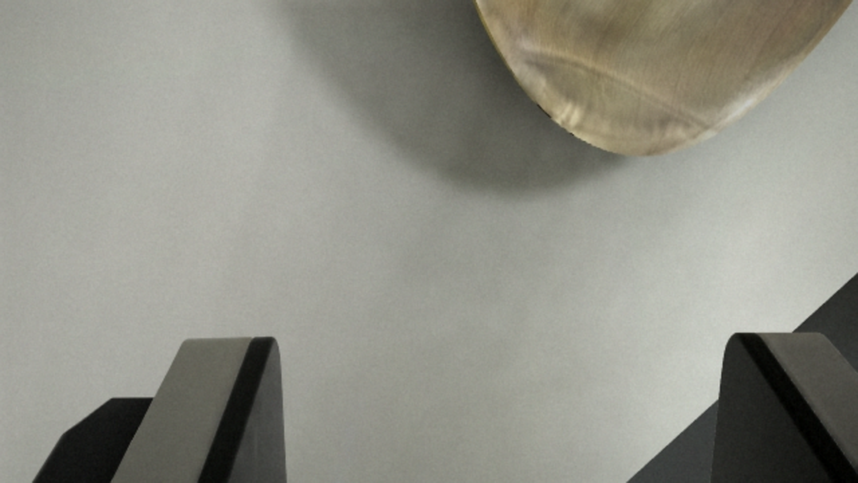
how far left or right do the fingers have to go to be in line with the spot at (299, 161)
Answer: left by 41 millimetres
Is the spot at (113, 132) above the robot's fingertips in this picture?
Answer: yes
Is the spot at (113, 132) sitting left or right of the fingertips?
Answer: left
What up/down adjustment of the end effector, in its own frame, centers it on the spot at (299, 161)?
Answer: down by 36 millimetres
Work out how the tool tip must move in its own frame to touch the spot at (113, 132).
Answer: left by 79 millimetres, down by 18 millimetres, forward by 152 millimetres
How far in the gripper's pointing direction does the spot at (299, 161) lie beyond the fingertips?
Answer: 184 millimetres
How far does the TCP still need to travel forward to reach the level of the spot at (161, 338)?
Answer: 159 millimetres
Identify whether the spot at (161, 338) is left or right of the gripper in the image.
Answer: left
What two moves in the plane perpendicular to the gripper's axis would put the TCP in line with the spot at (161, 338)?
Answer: left by 76 millimetres, down by 77 millimetres
